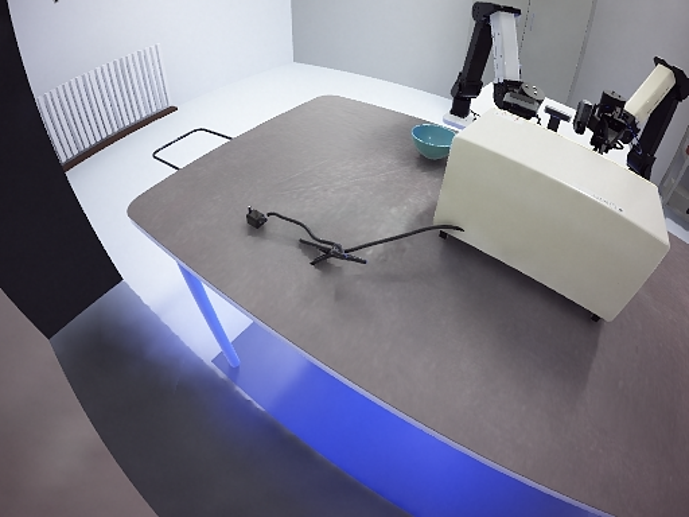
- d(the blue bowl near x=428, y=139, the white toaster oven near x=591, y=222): 21 inches.
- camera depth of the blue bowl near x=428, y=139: 33 inches.
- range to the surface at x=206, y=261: 22 inches.
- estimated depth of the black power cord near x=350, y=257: 20 inches.
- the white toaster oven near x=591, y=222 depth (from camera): 15 inches.
